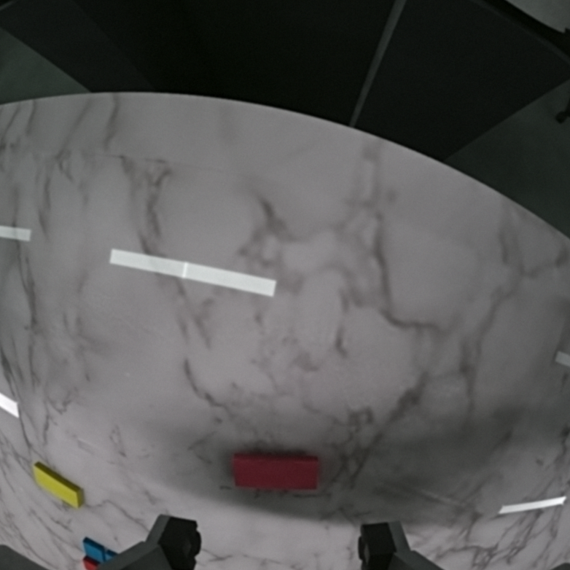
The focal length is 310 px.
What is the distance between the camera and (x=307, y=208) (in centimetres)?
13.0

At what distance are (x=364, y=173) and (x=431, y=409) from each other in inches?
4.67

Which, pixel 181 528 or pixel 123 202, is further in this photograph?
pixel 123 202

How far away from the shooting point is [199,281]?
0.135m

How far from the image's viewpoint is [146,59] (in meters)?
0.328

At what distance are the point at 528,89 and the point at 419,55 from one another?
0.101 m

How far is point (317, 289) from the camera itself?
0.434ft

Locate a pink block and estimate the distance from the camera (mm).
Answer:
[272,475], 133 mm

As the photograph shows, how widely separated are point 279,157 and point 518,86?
0.239 metres

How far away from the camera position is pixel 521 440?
131mm

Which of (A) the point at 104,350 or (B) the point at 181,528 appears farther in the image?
(A) the point at 104,350

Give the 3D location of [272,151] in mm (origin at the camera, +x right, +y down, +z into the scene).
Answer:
(-6, -60, 130)

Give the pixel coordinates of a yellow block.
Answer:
[44,476]

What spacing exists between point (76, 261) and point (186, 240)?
6.6 centimetres

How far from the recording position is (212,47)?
0.439 metres

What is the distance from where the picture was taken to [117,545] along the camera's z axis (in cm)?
15.2

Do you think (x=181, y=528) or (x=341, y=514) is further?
(x=341, y=514)

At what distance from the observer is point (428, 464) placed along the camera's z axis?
13.5 centimetres

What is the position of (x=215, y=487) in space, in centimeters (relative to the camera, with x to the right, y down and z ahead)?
(-4.1, 11.2, 14.2)
